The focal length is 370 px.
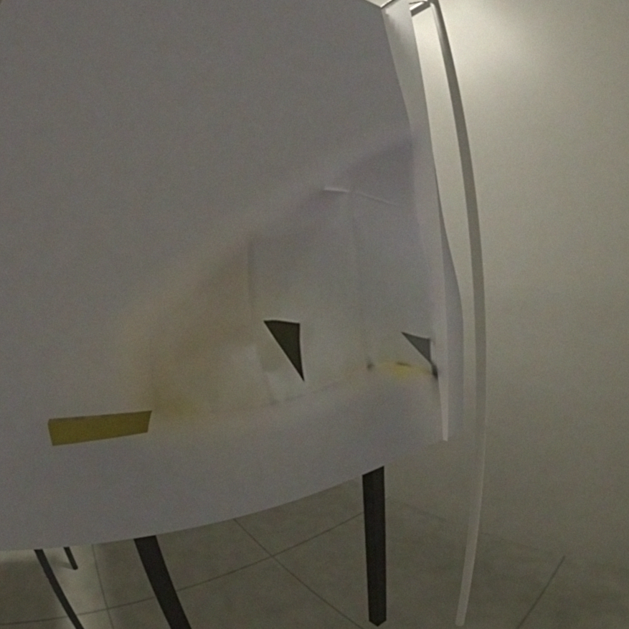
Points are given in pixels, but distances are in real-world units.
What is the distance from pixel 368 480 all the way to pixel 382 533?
0.149 metres

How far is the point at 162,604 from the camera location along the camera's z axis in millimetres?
417

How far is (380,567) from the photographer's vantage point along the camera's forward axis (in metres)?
0.701

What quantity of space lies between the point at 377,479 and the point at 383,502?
66 mm

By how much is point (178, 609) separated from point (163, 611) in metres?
0.027

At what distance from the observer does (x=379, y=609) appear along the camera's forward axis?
2.310ft

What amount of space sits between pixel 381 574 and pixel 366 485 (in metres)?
0.261

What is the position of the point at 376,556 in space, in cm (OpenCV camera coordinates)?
(12.8, 54.6, 69.2)

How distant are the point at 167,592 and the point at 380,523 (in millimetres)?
460

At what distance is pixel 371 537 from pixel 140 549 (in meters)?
0.494

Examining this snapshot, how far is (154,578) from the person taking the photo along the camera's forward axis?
417 millimetres

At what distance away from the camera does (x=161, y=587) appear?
16.55 inches

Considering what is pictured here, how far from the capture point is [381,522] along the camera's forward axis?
69.9 centimetres

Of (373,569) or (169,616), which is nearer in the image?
(169,616)

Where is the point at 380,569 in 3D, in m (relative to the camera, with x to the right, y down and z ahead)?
(0.139, 0.595, 0.701)

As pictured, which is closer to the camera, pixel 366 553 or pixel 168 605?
pixel 168 605

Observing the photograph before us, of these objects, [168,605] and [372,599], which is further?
[372,599]

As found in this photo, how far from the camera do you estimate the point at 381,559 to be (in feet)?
2.305

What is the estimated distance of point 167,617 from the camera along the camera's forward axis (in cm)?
41.7

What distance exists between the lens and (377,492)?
69.0 cm

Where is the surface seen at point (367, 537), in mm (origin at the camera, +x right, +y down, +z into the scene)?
(108, 498, 708)
